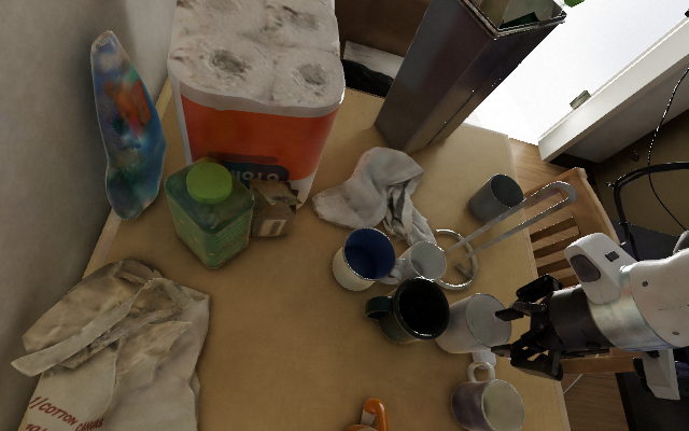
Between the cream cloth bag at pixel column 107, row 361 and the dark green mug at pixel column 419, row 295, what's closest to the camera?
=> The cream cloth bag.
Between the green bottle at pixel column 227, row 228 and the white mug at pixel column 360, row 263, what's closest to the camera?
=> The green bottle.
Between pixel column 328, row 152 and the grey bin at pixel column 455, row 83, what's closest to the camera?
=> The grey bin at pixel column 455, row 83.
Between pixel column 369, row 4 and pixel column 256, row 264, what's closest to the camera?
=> Pixel column 256, row 264.
